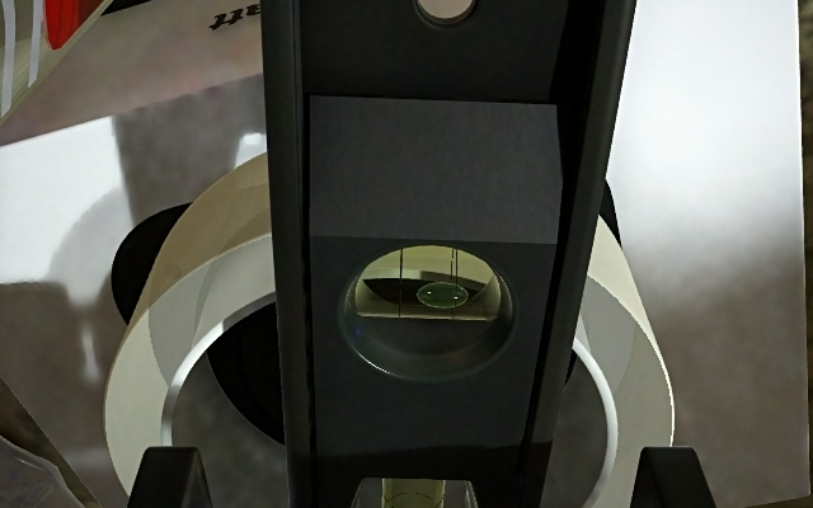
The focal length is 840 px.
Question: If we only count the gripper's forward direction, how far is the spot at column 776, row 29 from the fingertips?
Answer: 4.2 centimetres

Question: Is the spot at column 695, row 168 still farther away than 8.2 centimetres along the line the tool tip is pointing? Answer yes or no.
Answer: No

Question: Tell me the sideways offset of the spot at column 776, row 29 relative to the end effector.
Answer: Right: 5.6 centimetres

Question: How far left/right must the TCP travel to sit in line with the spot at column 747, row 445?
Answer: Right: 7.4 centimetres

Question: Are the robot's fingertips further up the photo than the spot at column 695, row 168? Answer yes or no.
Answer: No

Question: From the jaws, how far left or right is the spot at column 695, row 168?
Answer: Right: 4.8 centimetres

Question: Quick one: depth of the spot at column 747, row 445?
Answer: 18.7 centimetres

